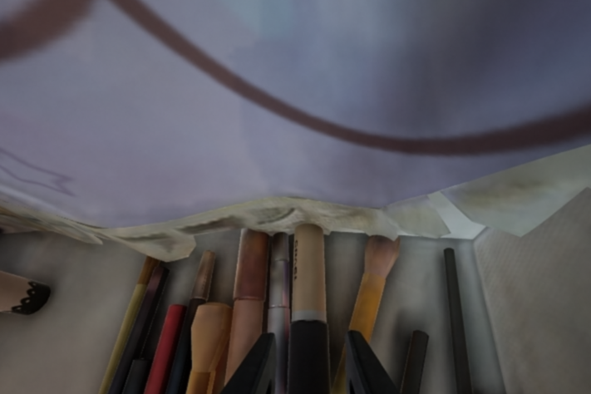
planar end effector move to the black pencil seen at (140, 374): left 8 cm / down 3 cm
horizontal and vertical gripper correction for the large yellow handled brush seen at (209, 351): left 5 cm / down 2 cm
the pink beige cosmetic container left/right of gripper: left
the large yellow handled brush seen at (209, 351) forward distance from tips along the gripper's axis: 1 cm
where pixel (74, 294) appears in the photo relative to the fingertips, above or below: above
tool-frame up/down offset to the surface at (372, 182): up 5 cm
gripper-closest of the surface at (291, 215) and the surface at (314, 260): the surface at (314, 260)
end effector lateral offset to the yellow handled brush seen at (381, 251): right 4 cm
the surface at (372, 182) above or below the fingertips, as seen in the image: above
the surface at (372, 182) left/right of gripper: right
